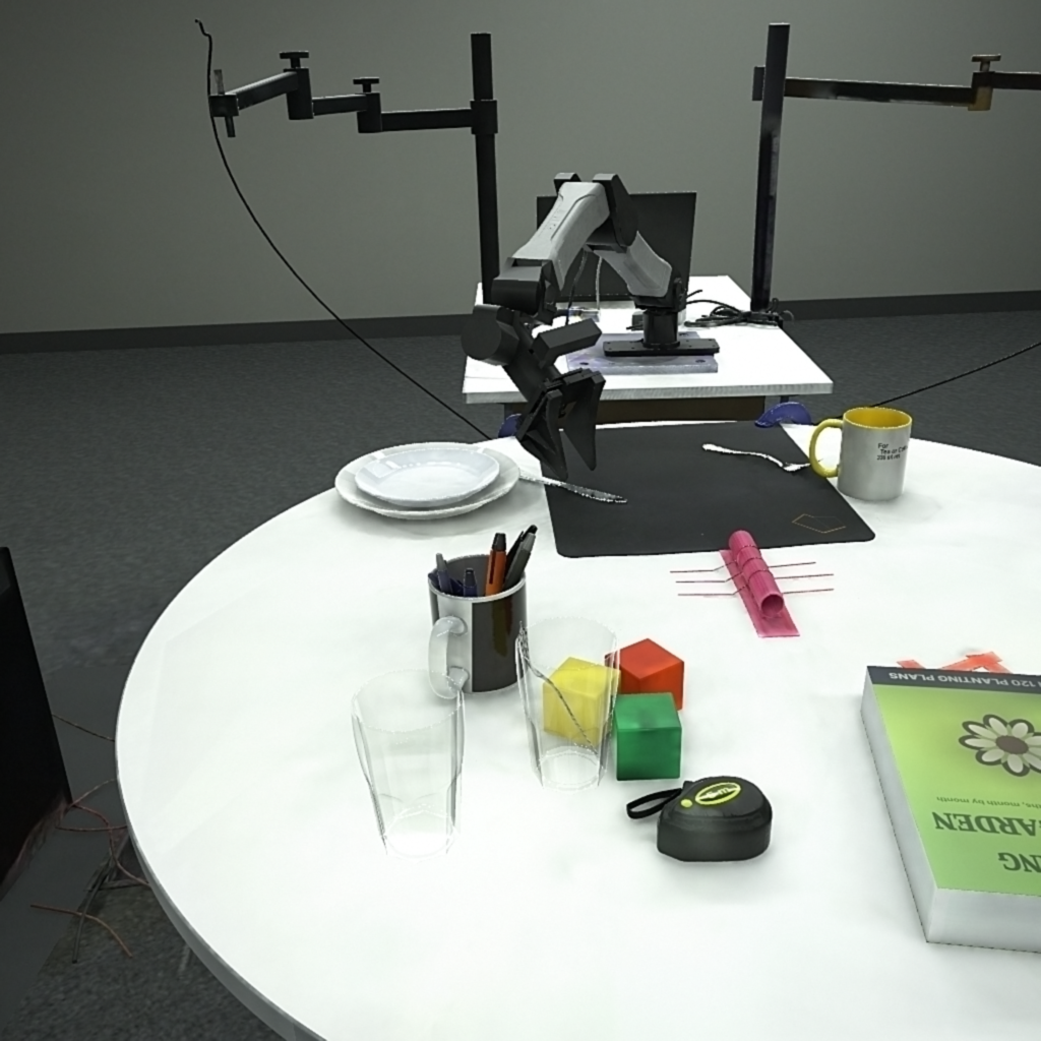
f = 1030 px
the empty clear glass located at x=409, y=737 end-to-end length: 14 cm
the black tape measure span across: 6 cm
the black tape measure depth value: 73 cm
